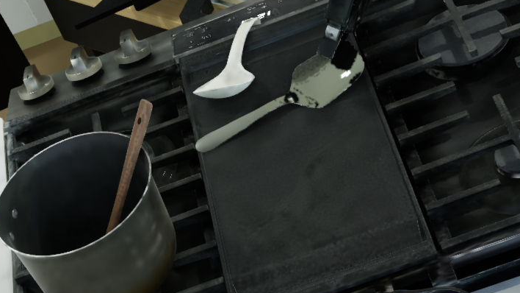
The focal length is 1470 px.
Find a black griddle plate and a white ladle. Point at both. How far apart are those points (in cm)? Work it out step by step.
Black griddle plate: pixel (266, 197), depth ≈ 173.0 cm
White ladle: pixel (226, 86), depth ≈ 185.4 cm
Offset across the image ≈ 13.6 cm
Depth offset = 185.4 − 173.0 = 12.4 cm
Straight-line distance = √(offset across the image² + depth offset²) = √(13.6² + 12.4²) = 18.4 cm
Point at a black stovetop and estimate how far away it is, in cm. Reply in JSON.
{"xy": [447, 205], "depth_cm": 161.6}
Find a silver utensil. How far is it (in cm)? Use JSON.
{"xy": [311, 84], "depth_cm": 184.2}
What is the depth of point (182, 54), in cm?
203.4
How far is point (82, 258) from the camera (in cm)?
159.6
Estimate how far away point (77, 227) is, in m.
1.785
